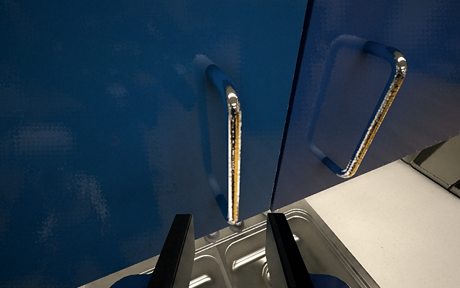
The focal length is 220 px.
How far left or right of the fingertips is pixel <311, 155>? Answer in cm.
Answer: Right: 7.3 cm.
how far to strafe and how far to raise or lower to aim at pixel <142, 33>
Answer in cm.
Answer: Left: 3.6 cm / up: 8.2 cm.
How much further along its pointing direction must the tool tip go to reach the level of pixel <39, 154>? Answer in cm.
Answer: 1.3 cm.
